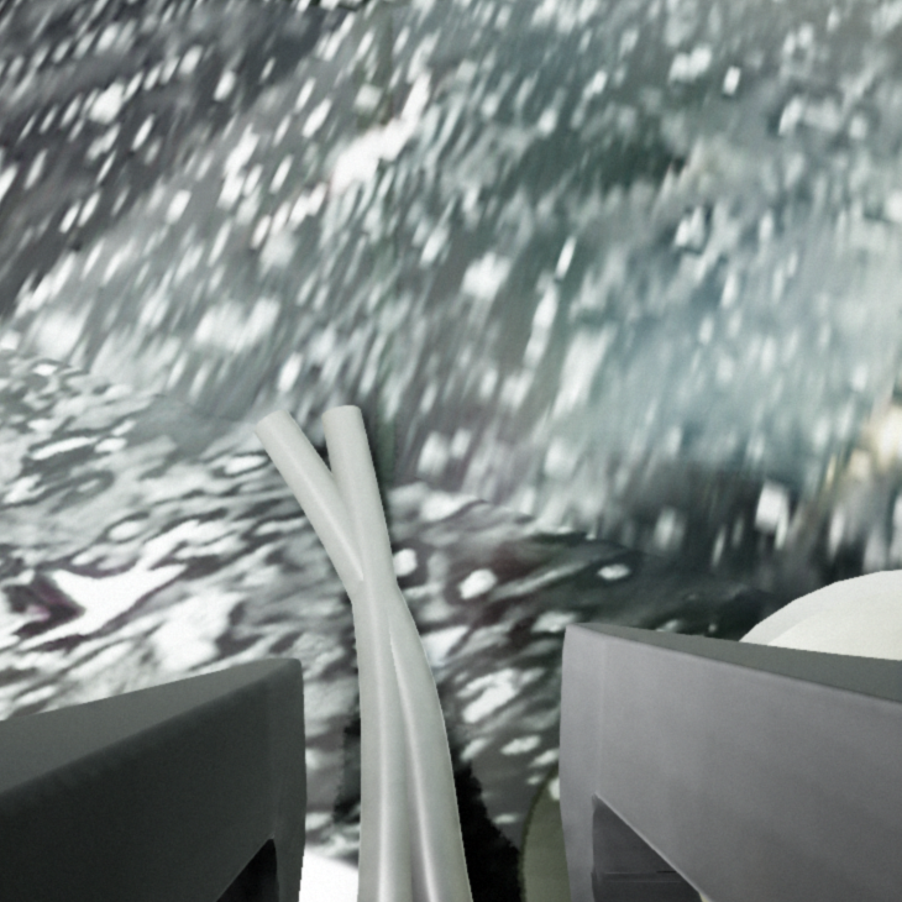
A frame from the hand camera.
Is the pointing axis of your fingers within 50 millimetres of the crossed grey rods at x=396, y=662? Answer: yep
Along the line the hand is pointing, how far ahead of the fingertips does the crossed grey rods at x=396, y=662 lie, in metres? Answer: 0.063
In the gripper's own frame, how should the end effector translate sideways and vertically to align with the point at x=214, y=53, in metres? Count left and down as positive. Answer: 0.041, -0.065
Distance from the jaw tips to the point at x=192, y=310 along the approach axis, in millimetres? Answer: 104
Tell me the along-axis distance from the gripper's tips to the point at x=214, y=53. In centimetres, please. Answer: 13.6
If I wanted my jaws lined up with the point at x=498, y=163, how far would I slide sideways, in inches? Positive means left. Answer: -0.5
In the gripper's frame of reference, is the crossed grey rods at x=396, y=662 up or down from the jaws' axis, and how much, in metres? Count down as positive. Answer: 0.025
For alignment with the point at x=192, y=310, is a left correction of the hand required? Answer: yep
